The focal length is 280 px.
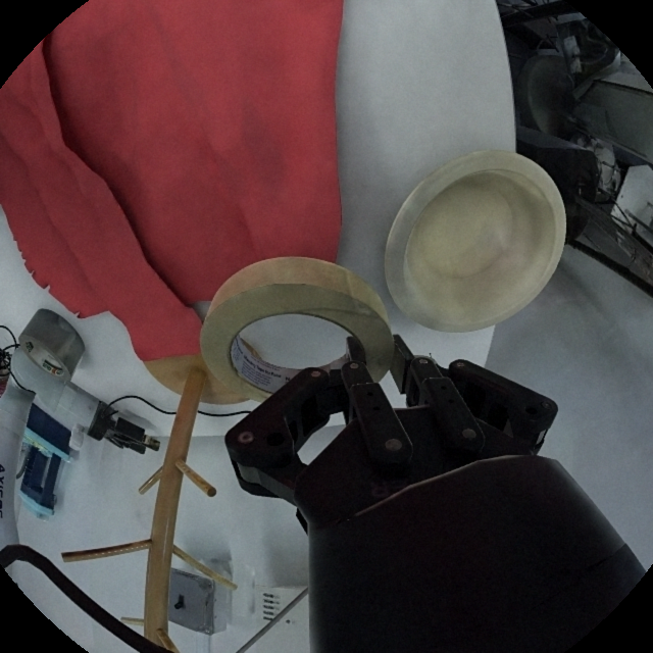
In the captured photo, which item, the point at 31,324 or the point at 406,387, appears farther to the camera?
the point at 31,324

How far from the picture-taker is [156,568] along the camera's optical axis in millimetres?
143

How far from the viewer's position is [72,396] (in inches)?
13.82

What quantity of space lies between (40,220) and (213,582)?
20.17 inches

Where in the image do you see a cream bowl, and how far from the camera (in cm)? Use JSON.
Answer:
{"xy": [437, 252], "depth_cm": 21.5}

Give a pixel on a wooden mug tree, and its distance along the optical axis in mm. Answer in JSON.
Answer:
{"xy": [169, 373], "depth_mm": 312}

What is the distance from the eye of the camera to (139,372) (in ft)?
1.10

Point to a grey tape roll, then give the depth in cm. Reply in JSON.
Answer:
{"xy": [64, 349], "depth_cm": 24.7}

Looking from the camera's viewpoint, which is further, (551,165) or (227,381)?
(551,165)

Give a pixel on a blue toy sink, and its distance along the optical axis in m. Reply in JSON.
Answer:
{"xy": [51, 430], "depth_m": 0.525}

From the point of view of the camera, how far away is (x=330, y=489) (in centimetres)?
6.7

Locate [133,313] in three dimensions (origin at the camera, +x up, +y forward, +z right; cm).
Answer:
(1.3, 23.7, -19.8)

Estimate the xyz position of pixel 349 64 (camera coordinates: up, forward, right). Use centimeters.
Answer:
(15.9, 11.5, 1.4)

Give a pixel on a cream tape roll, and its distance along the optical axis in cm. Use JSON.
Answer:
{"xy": [288, 275], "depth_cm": 12.5}

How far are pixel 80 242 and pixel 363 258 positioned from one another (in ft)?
0.83

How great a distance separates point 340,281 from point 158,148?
153mm

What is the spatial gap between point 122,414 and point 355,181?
1.942ft

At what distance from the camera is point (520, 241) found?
195 mm

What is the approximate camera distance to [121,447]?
46.2 cm

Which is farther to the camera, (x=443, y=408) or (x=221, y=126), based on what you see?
(x=221, y=126)

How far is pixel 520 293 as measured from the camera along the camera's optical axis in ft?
0.67

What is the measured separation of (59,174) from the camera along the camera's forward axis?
125 mm
